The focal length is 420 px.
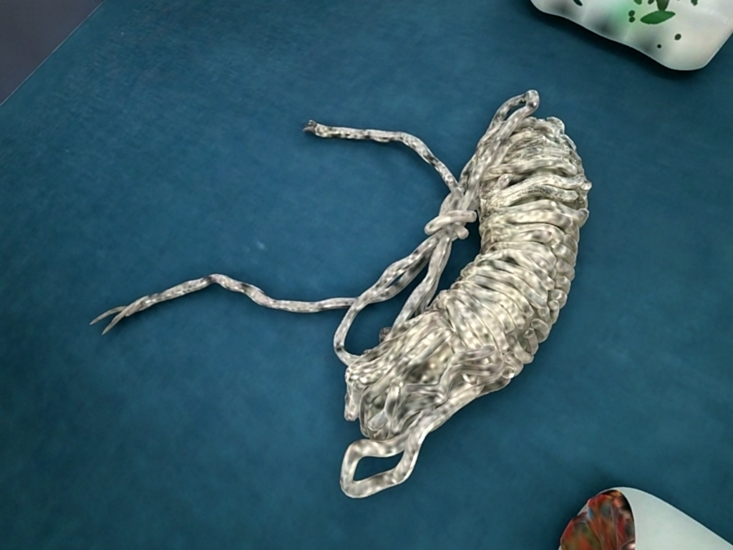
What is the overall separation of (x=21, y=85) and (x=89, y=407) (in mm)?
237

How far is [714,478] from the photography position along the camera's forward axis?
157 mm

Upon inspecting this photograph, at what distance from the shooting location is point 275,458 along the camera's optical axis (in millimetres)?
182

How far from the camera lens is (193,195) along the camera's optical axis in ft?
0.777

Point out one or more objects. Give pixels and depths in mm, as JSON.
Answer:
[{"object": "coiled rope", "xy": [395, 400], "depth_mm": 142}]

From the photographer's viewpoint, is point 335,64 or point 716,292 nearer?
point 716,292

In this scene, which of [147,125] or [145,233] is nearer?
[145,233]

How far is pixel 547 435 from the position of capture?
0.558 feet

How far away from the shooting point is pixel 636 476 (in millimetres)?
161

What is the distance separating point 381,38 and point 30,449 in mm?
288

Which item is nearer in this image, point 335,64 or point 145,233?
point 145,233

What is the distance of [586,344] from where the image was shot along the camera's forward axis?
180 mm

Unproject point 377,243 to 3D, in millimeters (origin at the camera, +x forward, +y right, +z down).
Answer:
(211, 6, -16)

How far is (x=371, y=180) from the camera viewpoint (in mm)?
224

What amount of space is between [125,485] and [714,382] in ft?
0.822

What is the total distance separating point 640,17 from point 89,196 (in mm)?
309

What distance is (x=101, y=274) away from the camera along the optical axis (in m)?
0.227

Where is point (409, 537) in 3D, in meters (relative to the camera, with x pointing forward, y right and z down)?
(0.164, 0.017, 0.102)
